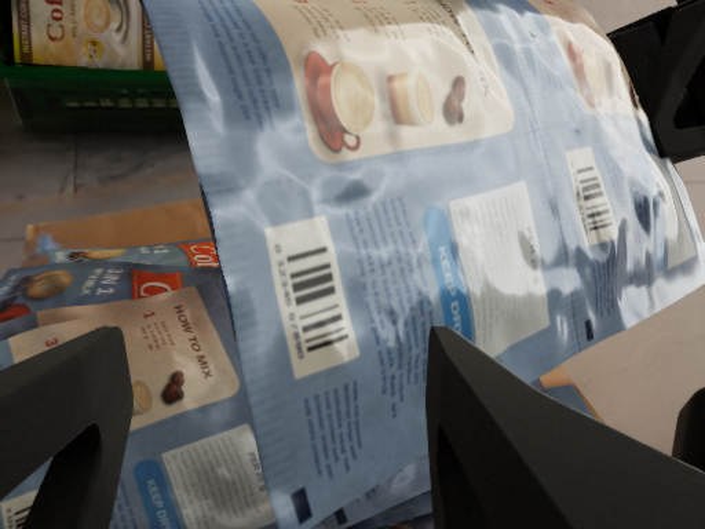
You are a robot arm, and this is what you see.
[request] Quick one: depth of the spot at (387,514) (millimeters)? Number only.
[reply] 325
[request] how far between the spot at (26,365) and the spot at (387,514)
(in millimeters) Number only.
[reply] 259
[request] Is the spot at (412,434) located more distant from the camera compared to the spot at (83,441)? Answer yes or no.
[reply] Yes.
[request] Compute the norm of the vector from the spot at (412,434) to the spot at (503,183). (in millimeters) Number only.
[reply] 77
[request] Find the depth of the spot at (503,183). (in millimeters) Number only.
[reply] 222
[request] What is the distance between the spot at (83,441) and the spot at (478,24), measured point to point (millimeters)? Number only.
[reply] 179
